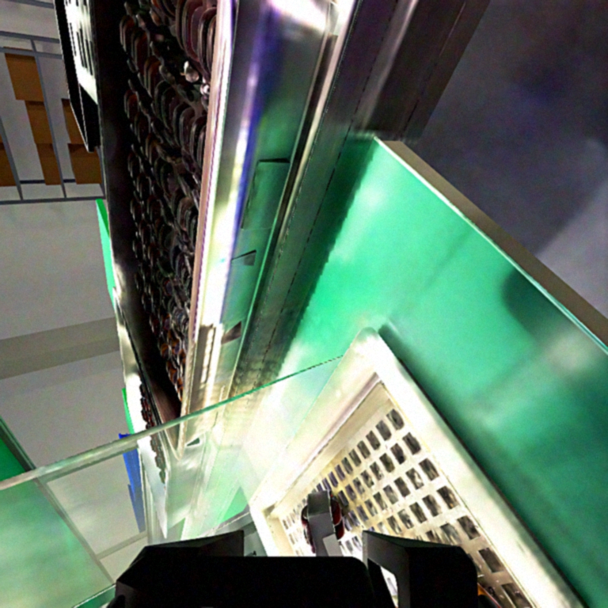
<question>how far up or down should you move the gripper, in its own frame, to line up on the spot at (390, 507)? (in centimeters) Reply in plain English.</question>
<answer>You'd move 2.0 cm down.</answer>
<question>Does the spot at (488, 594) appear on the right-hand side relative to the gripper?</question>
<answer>yes</answer>
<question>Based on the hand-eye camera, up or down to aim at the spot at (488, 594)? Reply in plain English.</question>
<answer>The answer is down.</answer>
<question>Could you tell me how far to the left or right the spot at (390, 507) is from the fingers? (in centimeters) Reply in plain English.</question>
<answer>Close to 6.3 cm right.</answer>
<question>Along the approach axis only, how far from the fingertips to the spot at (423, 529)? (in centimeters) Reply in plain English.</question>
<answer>6.5 cm from the fingertips.</answer>
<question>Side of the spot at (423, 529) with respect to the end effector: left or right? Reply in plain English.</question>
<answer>Going by the photo, right.</answer>
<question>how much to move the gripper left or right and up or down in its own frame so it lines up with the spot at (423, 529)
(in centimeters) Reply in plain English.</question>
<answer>Move the gripper 7.8 cm right and 2.3 cm down.</answer>
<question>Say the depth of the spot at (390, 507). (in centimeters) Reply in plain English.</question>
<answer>Roughly 26.7 cm from the viewpoint.</answer>
